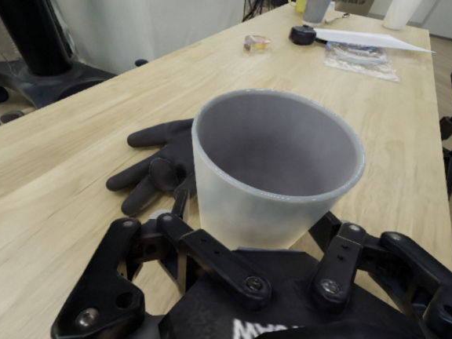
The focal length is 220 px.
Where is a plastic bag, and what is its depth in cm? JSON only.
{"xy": [337, 52], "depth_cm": 51.8}
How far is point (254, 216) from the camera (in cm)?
9.4
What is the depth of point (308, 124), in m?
0.137
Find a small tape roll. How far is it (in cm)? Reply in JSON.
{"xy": [251, 42], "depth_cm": 49.6}
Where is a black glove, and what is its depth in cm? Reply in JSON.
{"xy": [159, 167], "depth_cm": 22.0}
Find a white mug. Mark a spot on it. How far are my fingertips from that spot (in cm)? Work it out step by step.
Where the fingertips would meet: at (244, 197), depth ≈ 17.3 cm
White mug: at (278, 155), depth ≈ 16.3 cm
Forward = object depth - fingertip depth = 16.3 - 17.3 = -1.0 cm
Right of the fingertips ≈ 2.5 cm
Down from the fingertips ≈ -3.3 cm
Total distance = sqrt(forward^2 + right^2 + down^2) = sqrt((-1.0)^2 + 2.5^2 + (-3.3)^2) = 4.3 cm
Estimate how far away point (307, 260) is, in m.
0.092
